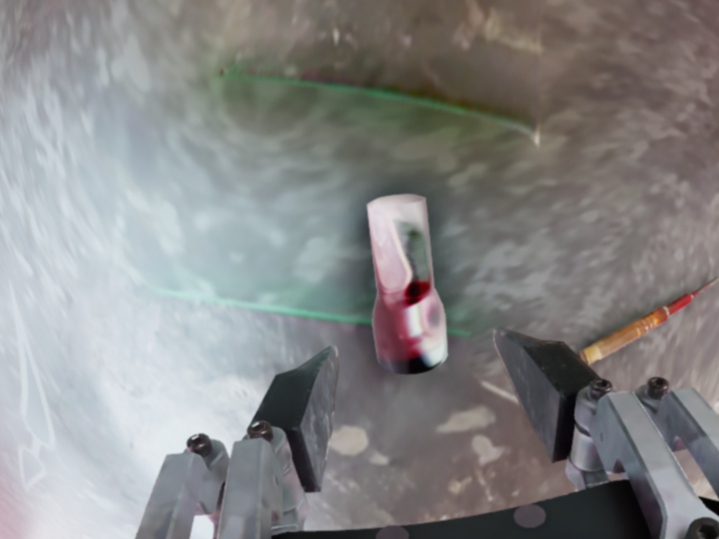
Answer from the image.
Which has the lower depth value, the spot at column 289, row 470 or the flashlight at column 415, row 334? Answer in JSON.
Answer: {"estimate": "spot at column 289, row 470"}
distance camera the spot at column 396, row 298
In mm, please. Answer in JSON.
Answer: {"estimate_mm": 165}
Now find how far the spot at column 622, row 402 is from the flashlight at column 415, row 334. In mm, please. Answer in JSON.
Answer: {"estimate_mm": 115}
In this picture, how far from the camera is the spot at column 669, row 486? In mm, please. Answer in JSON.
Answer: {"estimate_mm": 31}
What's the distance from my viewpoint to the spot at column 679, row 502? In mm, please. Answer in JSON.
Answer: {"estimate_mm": 28}
